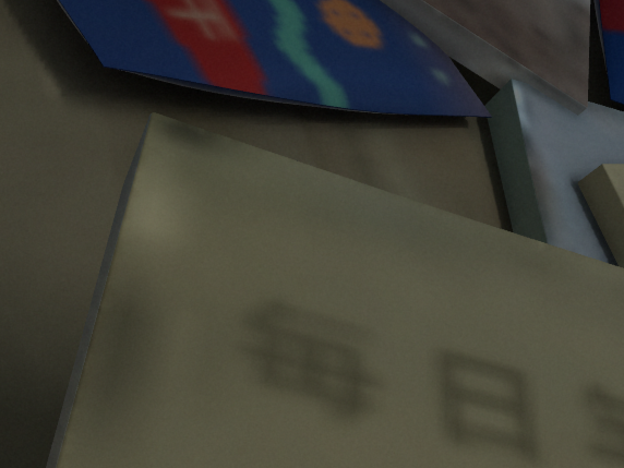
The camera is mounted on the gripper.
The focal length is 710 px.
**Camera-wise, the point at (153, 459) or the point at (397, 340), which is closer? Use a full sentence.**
Looking at the point at (153, 459) and the point at (397, 340), the camera sits closer to the point at (153, 459).

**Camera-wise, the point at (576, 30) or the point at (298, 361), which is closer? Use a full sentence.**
Looking at the point at (576, 30) and the point at (298, 361), the camera sits closer to the point at (298, 361).

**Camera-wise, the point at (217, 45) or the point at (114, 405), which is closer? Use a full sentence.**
Looking at the point at (217, 45) and the point at (114, 405), the camera sits closer to the point at (114, 405).

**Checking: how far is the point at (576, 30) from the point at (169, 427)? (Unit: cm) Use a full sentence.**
The point at (576, 30) and the point at (169, 427) are 39.0 cm apart.

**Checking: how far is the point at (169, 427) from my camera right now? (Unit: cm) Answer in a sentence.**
The camera's distance to the point at (169, 427) comes out to 10.5 cm.

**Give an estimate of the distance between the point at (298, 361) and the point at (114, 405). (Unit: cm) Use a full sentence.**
The estimated distance from the point at (114, 405) to the point at (298, 361) is 3.3 cm.

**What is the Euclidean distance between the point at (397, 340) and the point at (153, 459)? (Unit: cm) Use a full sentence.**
The segment joining the point at (397, 340) and the point at (153, 459) has a length of 5.1 cm.

